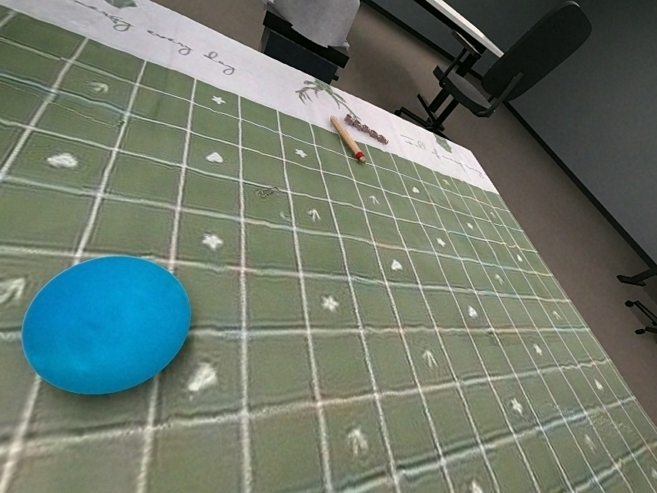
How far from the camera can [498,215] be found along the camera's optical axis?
0.55 meters

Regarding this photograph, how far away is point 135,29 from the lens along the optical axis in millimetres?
350

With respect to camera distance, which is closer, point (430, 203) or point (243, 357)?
point (243, 357)

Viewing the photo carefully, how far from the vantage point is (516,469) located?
0.24 m

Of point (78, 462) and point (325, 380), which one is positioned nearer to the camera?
point (78, 462)

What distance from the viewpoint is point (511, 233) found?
53.4 centimetres

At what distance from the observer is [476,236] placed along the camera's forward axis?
0.46 metres

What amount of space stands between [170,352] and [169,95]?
10.83 inches

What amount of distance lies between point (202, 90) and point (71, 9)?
0.14 metres

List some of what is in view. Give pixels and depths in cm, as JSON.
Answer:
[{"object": "wooden stick", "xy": [353, 149], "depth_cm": 41.7}]

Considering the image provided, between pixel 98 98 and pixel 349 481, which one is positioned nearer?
pixel 349 481

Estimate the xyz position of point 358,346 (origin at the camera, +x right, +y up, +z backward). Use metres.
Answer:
(0.025, -0.080, -0.239)

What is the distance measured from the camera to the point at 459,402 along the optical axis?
0.26 m

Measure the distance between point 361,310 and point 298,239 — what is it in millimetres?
86

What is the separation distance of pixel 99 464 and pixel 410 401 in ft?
0.64

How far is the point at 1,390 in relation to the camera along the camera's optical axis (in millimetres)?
142

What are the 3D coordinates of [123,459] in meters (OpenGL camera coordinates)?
(-0.096, -0.101, -0.146)

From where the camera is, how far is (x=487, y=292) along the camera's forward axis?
0.38 meters
